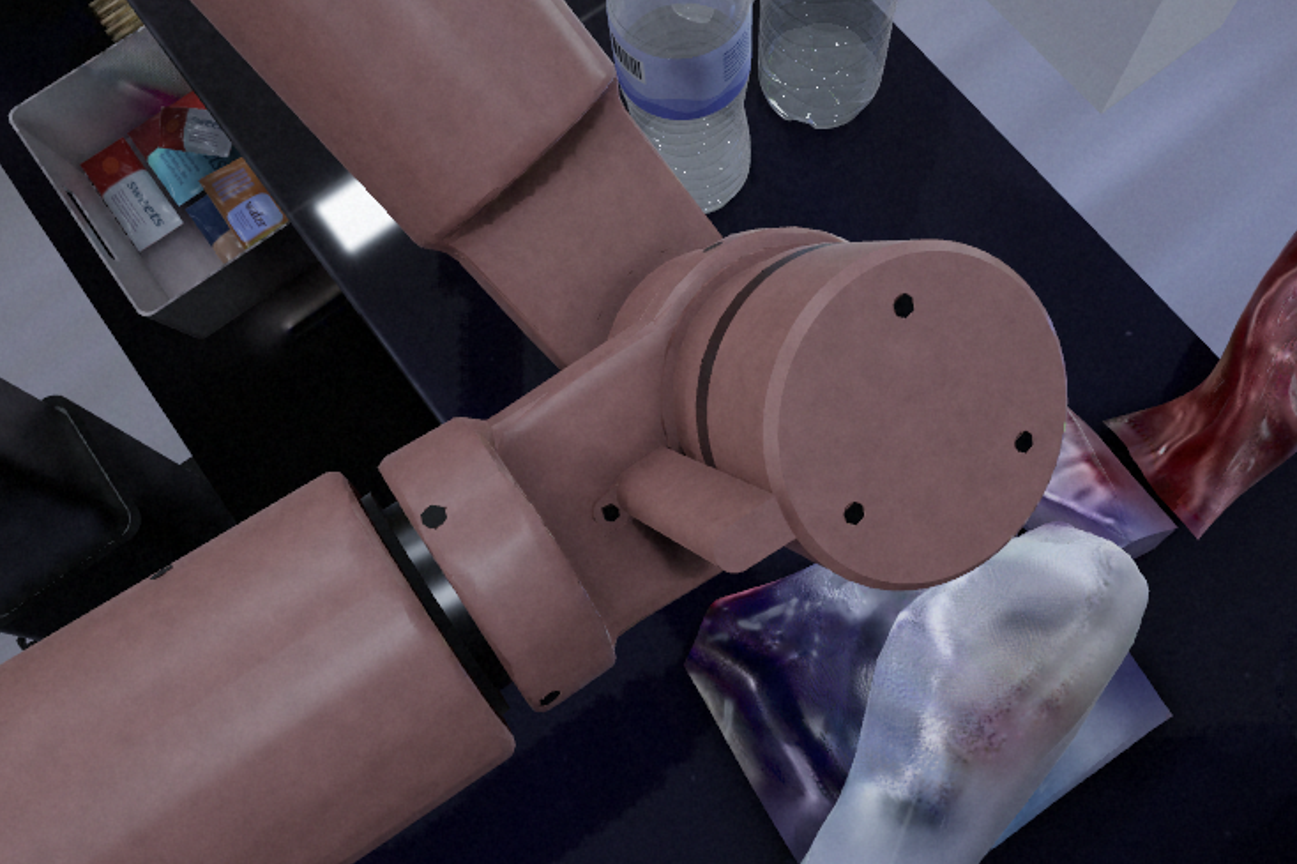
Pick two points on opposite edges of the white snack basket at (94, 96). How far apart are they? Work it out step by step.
Actual size ≈ 26.0 cm
Edges: (78, 67), (244, 310)
Size in the image = √((244 - 78)² + (310 - 67)²) = 294 px
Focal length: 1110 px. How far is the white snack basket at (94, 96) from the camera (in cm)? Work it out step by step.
Distance from the camera = focal length · actual size / size in the image = 1110 · 26.0 / 294 = 98.2 cm
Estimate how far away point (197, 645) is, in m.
0.202
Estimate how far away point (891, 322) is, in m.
0.197
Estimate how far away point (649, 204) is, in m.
0.289
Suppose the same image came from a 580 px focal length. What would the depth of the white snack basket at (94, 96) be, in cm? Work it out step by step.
Distance from the camera = focal length · actual size / size in the image = 580 · 26.0 / 294 = 51.3 cm
